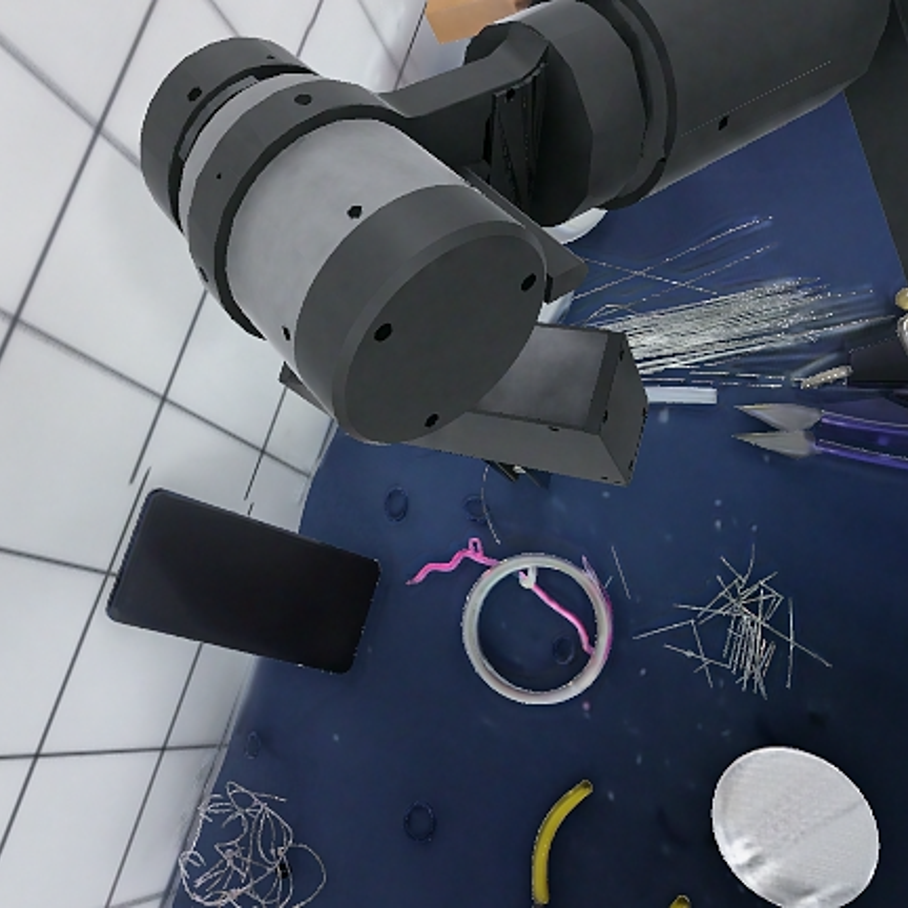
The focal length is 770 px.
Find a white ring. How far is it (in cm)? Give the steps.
Pixel: (539, 558)
Opposite edges: (537, 553), (537, 704)
Span in pixels = 704 - 553 = 151 px
Actual span: about 8.8 cm
Depth = focal length * actual span / span in pixels = 770 * 8.8 / 151 = 44.9 cm
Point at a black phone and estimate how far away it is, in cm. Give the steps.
Pixel: (261, 572)
Opposite edges: (225, 648), (266, 523)
Span in pixels = sqrt((266 - 225)^2 + (648 - 523)^2) = 132 px
Actual span: about 7.8 cm
Depth = focal length * actual span / span in pixels = 770 * 7.8 / 132 = 45.5 cm
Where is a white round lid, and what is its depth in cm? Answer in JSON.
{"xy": [770, 814], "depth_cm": 37.1}
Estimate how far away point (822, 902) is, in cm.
35.3
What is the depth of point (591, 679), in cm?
44.2
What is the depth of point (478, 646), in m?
0.477
